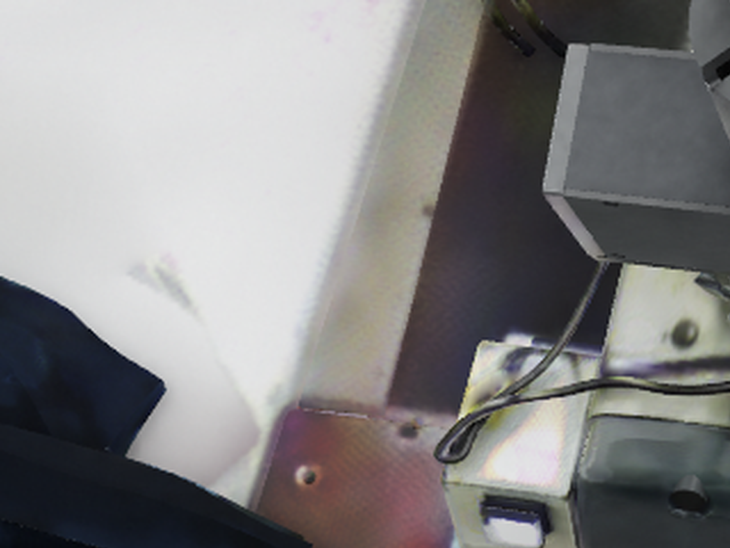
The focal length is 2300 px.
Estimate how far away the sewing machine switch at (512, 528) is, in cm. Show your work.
Actual span ≈ 2.3 cm
Edge pixels: (481, 524), (542, 533)
Span in pixels = √((542 - 481)² + (533 - 524)²) = 62 px
Distance = focal length × actual span / span in pixels = 2300 × 2.3 / 62 = 85.3 cm
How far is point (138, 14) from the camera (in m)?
1.425
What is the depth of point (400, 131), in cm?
132.7
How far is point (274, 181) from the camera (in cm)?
133.2
